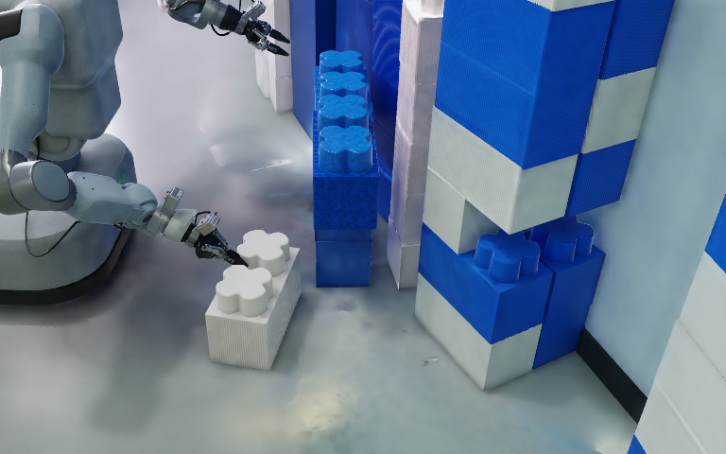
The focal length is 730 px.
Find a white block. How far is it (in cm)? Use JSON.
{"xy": [251, 308], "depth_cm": 167.2}
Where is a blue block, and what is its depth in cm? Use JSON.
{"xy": [354, 203], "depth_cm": 167.6}
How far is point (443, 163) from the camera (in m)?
1.601
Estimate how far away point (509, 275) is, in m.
1.561
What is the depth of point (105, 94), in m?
1.783
